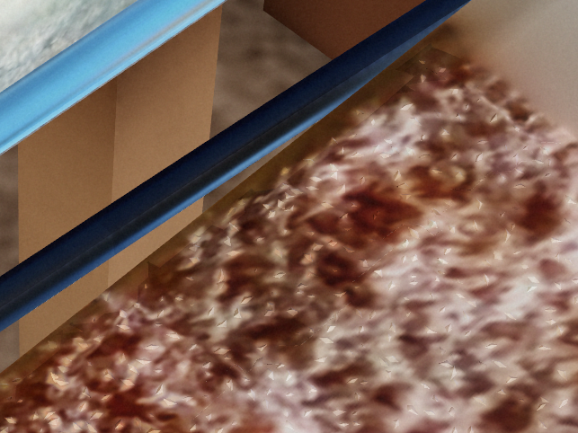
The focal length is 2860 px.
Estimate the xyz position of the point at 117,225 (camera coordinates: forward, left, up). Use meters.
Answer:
(1.063, 0.064, -0.003)

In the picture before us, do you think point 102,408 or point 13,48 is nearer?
point 102,408

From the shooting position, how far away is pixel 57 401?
36.31 inches

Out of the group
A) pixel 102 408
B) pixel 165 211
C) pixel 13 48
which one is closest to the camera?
pixel 102 408

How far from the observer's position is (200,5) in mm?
978

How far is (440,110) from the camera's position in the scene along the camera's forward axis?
3.267 feet

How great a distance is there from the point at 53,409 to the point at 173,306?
0.178ft

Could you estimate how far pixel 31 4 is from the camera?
0.972 m

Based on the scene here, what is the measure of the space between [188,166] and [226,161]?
0.053 feet

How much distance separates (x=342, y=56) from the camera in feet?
3.733

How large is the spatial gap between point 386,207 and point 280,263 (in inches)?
1.75

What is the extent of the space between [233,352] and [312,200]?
0.066 metres

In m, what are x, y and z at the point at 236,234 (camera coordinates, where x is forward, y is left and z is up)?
(0.960, 0.017, -0.006)

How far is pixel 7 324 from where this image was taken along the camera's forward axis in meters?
1.035

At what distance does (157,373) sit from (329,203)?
3.49 inches

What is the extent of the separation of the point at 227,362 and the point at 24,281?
0.133 metres

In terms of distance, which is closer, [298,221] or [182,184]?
[298,221]

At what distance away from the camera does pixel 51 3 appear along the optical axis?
0.981m

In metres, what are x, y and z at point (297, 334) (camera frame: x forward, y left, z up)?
(0.939, -0.003, -0.039)

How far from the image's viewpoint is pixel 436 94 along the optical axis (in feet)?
3.276

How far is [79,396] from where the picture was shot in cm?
92.4

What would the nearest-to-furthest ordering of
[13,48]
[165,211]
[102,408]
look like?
[102,408], [13,48], [165,211]

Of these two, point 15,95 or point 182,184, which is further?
point 182,184
